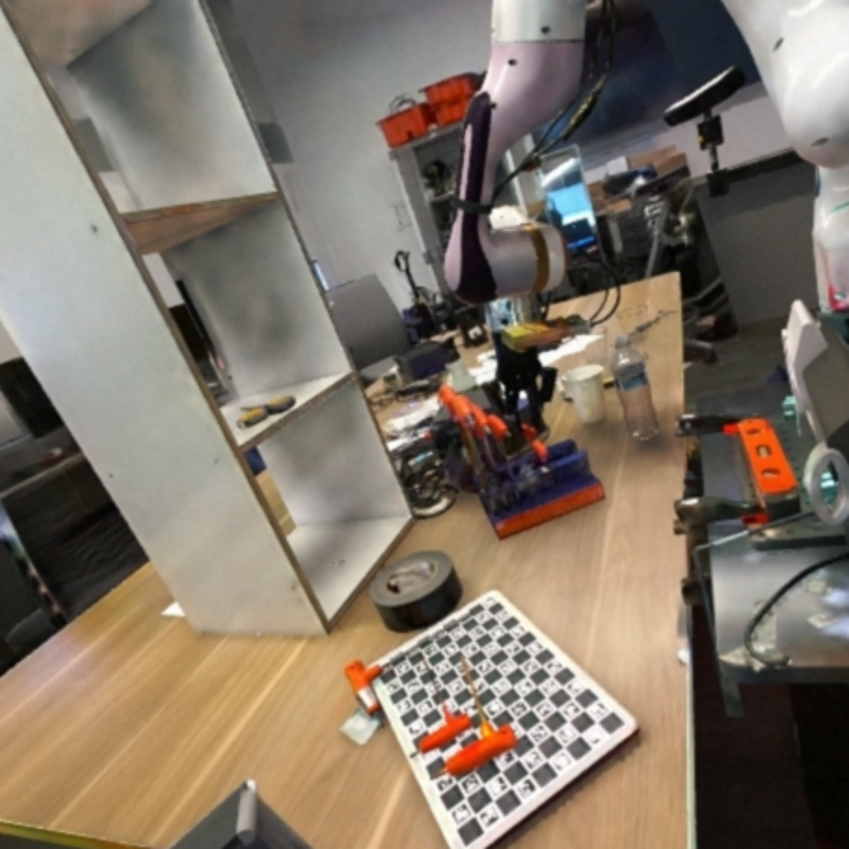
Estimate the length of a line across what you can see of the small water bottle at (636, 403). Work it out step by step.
True size ≈ 18.8 cm
Edge pixels: (622, 344), (645, 439)
Size in the image = √((645 − 622)² + (439 − 344)²) = 98 px
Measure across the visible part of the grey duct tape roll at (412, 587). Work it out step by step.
True size ≈ 12.1 cm
Edge pixels: (378, 611), (456, 572)
Size in the image = √((456 − 378)² + (611 − 572)²) = 87 px
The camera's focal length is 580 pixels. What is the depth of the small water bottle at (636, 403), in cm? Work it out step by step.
Depth = focal length × true size ÷ size in the image = 580 × 18.8 ÷ 98 = 111.3 cm
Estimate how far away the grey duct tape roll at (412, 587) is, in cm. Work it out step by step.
Depth = focal length × true size ÷ size in the image = 580 × 12.1 ÷ 87 = 80.7 cm
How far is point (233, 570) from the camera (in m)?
0.869
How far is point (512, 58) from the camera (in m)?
0.663
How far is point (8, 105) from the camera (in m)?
0.623
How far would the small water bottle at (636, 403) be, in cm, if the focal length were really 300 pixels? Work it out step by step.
Depth = focal length × true size ÷ size in the image = 300 × 18.8 ÷ 98 = 57.6 cm
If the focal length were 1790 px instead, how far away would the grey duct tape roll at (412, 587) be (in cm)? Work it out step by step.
Depth = focal length × true size ÷ size in the image = 1790 × 12.1 ÷ 87 = 249.0 cm
